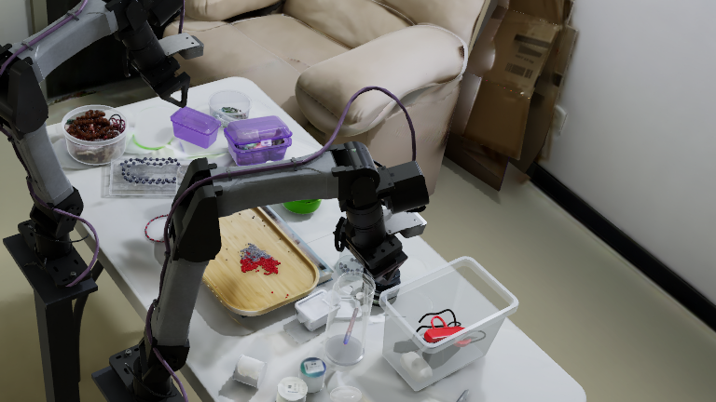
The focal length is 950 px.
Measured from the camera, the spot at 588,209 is 340cm away.
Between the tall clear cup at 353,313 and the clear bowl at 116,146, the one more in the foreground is the tall clear cup.
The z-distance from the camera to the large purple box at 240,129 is 215cm.
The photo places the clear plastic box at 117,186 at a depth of 206cm.
